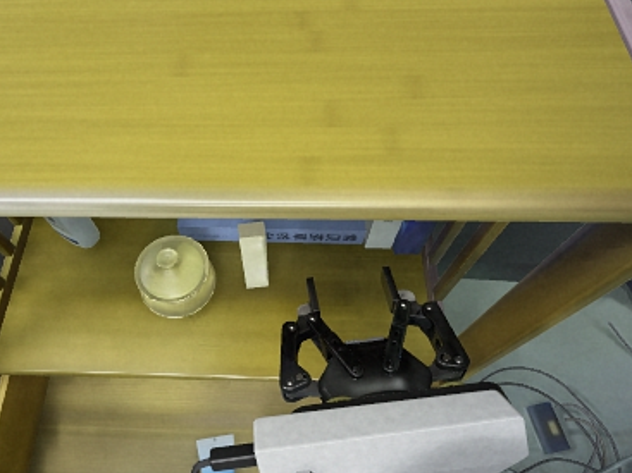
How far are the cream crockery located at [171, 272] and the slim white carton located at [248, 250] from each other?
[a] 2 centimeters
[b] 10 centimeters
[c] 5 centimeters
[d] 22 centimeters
[b]

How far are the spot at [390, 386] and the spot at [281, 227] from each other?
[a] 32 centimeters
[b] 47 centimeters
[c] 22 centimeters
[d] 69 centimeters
[a]

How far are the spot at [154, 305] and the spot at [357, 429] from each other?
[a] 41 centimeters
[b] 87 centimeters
[a]

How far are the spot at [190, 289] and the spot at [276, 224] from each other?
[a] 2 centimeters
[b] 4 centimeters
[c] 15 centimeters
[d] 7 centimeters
[c]

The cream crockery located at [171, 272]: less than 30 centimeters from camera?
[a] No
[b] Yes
[a]

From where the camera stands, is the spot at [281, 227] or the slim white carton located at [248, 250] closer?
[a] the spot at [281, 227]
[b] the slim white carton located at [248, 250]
[b]

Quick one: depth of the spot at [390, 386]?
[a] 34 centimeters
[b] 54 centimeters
[a]

